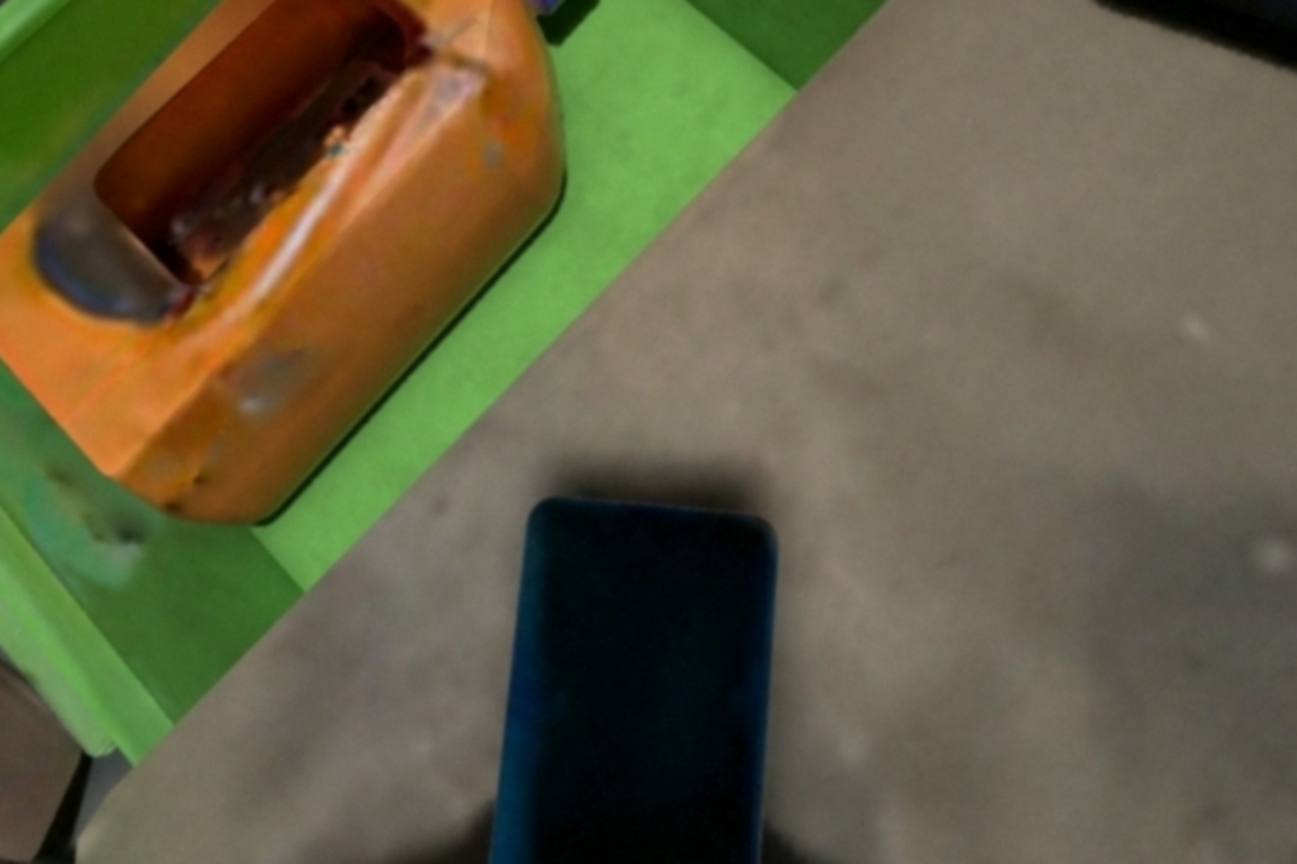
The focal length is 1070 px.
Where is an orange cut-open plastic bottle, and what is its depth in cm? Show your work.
Position in the image: (317, 240)
Opposite edges: (154, 72), (434, 336)
Size in pixels = √((434 - 154)² + (336 - 72)²) = 385 px
Real size ≈ 11.2 cm
Depth = focal length · real size / size in pixels = 1070 · 11.2 / 385 = 31.1 cm
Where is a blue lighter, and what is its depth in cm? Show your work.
Position in the image: (671, 690)
Opposite edges: (505, 719), (766, 743)
Size in pixels = √((766 - 505)² + (743 - 719)²) = 262 px
Real size ≈ 2.4 cm
Depth = focal length · real size / size in pixels = 1070 · 2.4 / 262 = 9.8 cm
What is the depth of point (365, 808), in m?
0.131
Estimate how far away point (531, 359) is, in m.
0.352
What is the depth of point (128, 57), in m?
0.330
